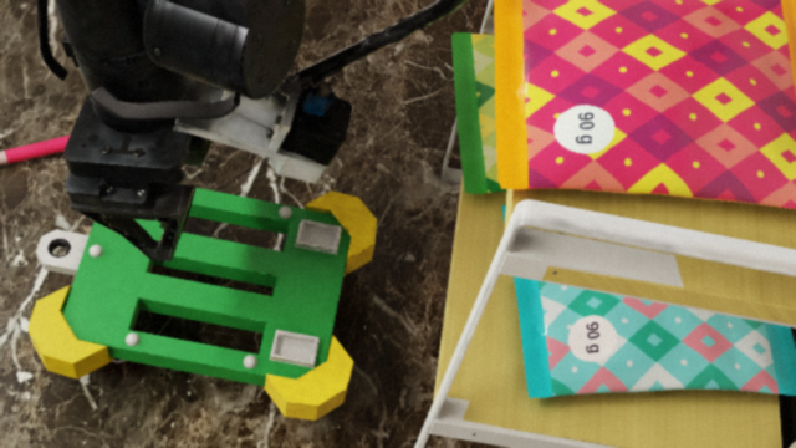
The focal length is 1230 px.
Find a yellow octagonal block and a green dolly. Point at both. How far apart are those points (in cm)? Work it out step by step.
Yellow octagonal block: at (60, 350), depth ≈ 77.2 cm
Green dolly: at (316, 373), depth ≈ 78.6 cm
Offset across the image ≈ 16.0 cm
Depth offset = 78.6 − 77.2 = 1.4 cm
Total distance = √(offset across the image² + depth offset²) = √(16.0² + 1.4²) = 16.1 cm
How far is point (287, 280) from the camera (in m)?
0.826
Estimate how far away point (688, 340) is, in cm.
68.9
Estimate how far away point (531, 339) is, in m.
0.691
